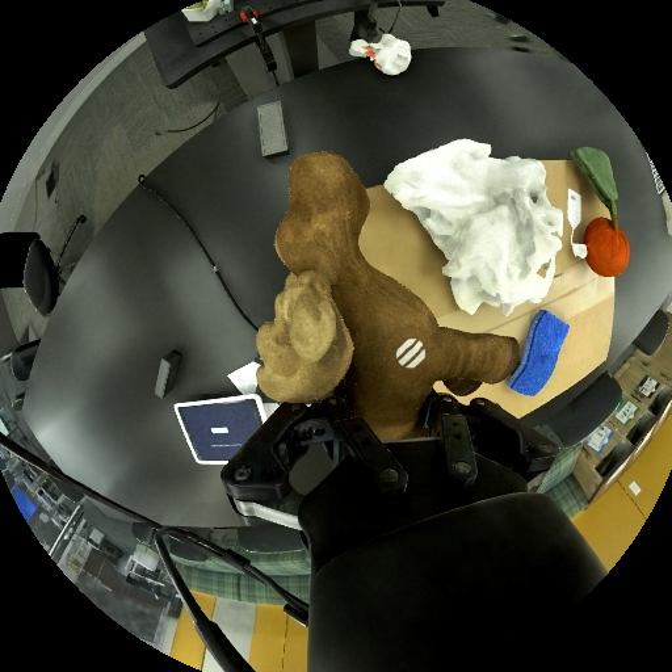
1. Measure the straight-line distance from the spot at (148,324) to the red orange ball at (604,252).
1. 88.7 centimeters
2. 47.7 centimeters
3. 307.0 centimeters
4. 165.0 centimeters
1.
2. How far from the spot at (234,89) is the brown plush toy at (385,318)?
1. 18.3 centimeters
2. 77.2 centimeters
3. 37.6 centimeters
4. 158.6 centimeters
4.
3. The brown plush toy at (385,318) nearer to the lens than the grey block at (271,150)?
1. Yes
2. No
1.
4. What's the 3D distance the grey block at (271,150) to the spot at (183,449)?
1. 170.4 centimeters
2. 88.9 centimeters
2.
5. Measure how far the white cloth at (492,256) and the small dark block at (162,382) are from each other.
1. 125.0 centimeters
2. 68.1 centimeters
2.
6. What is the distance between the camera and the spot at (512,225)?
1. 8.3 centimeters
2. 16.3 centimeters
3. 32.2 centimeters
2.
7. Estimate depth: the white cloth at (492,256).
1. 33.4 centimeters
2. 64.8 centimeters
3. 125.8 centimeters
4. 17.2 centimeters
4.
